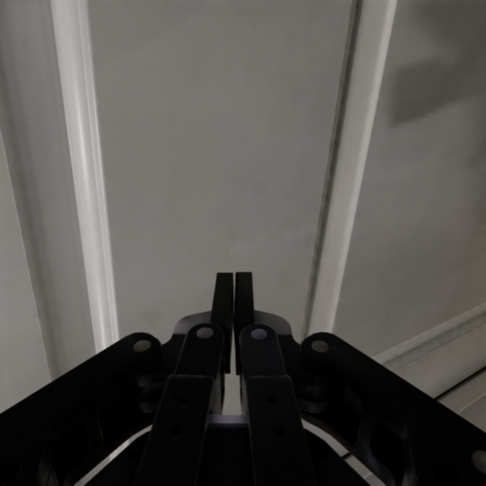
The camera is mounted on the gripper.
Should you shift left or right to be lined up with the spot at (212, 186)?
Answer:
Left.
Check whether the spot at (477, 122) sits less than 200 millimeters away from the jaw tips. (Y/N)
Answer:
N.
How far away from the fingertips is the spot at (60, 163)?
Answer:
132 millimeters.
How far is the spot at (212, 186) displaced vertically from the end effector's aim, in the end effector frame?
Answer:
Up 10 millimeters.
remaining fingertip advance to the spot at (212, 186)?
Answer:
119 millimeters.
